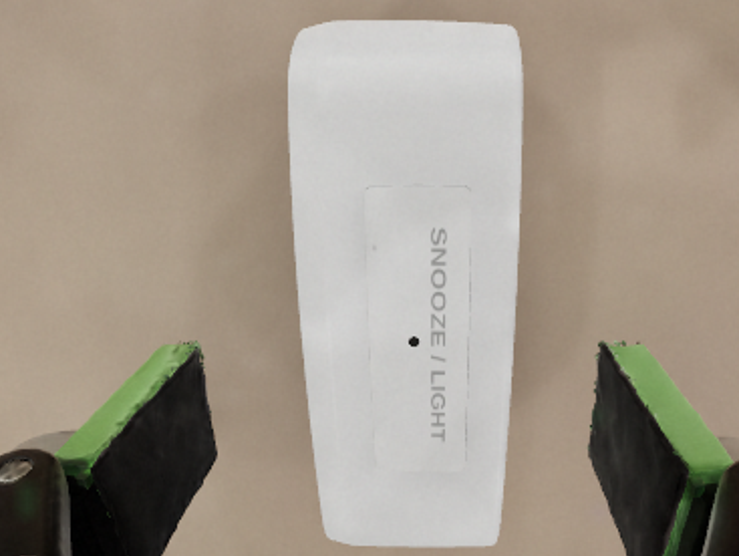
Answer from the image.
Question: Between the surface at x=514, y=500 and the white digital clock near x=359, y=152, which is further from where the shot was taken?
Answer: The surface at x=514, y=500

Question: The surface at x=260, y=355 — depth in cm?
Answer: 20.2 centimeters

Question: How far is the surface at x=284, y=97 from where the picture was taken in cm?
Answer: 17.6 centimeters

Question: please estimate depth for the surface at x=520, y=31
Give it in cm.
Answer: 16.2 centimeters

